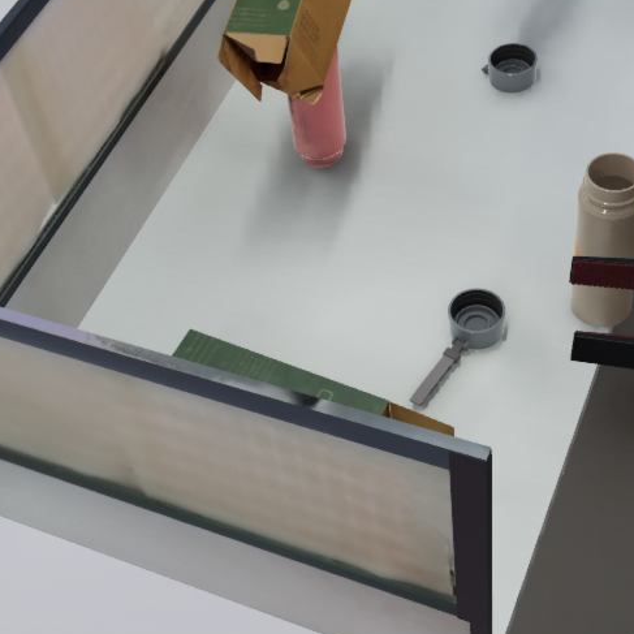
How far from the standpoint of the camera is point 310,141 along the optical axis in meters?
1.336

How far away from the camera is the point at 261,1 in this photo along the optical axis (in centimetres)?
117.0

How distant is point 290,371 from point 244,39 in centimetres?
30.8

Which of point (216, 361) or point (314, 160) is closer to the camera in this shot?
point (216, 361)

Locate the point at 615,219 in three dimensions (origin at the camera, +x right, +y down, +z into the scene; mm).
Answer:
(254, -84, 1080)

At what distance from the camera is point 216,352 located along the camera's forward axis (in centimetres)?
115.4

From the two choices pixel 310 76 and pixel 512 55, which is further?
pixel 512 55

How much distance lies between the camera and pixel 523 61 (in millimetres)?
1427

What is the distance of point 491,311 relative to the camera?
1216 millimetres

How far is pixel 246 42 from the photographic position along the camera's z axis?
1.139m

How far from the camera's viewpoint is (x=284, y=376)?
112.9 centimetres

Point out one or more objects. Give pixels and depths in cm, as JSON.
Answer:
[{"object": "beige bottle", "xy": [607, 232], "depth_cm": 109.5}, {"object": "grey lid", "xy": [477, 309], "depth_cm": 122.4}]

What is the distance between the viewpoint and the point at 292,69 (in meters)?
1.145

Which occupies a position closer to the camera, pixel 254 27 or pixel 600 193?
pixel 600 193

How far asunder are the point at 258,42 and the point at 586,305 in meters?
0.392

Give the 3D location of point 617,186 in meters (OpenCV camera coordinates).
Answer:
(0.267, -0.116, 1.124)

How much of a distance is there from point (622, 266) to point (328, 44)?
0.387 metres

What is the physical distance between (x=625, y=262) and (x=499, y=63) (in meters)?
0.529
